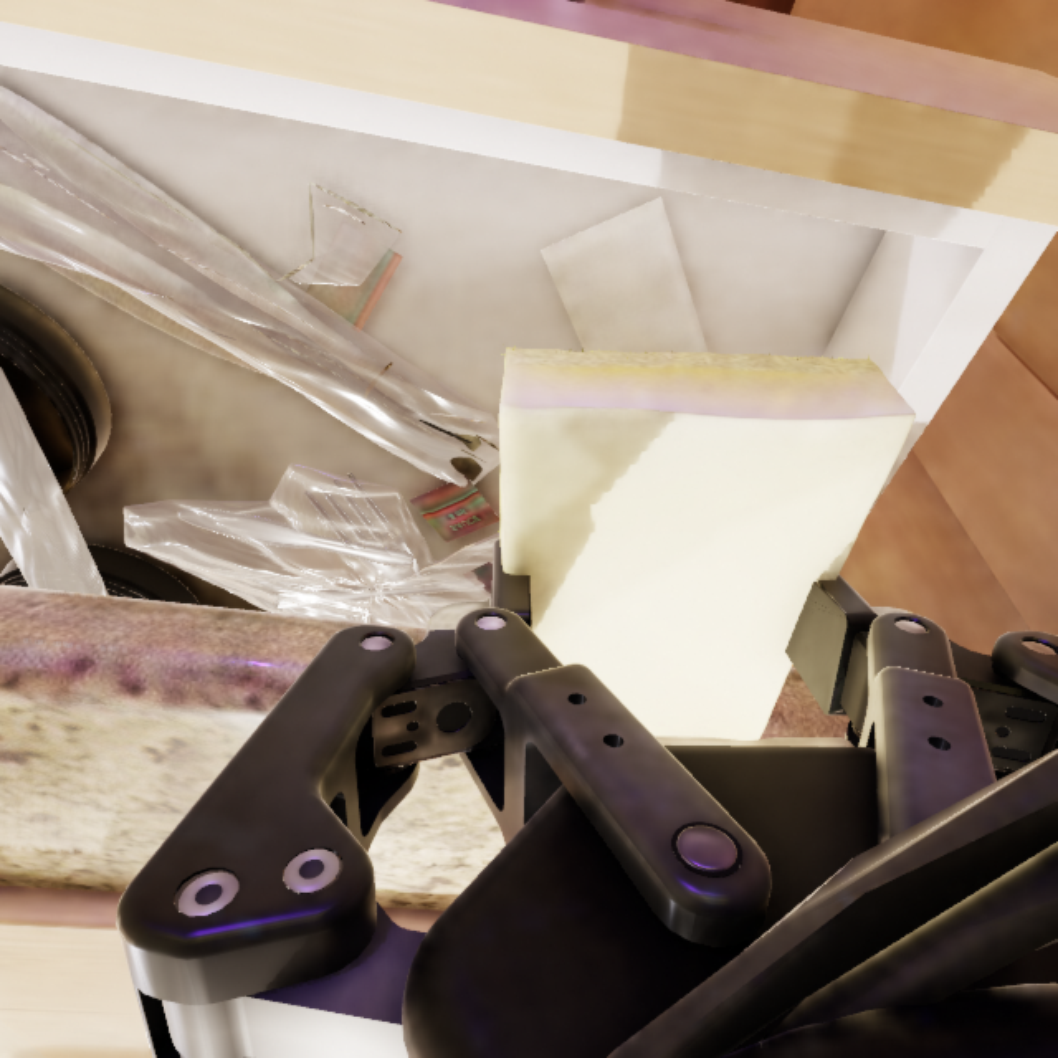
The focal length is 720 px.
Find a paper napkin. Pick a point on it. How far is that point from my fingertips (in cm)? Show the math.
Where the fingertips would meet: at (646, 571), depth ≈ 17.2 cm
Paper napkin: at (625, 268), depth ≈ 25.4 cm
Ahead = object depth - fingertip depth = 25.4 - 17.2 = 8.2 cm
Right of the fingertips ≈ 0.6 cm
Down from the fingertips ≈ -10.2 cm
Total distance = √(ahead² + right² + down²) = √(8.2² + 0.6² + (-10.2)²) = 13.1 cm
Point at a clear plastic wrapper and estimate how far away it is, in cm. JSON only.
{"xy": [152, 255], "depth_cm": 24.3}
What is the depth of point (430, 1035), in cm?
6.2
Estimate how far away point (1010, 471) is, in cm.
36.5
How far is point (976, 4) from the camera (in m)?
0.437
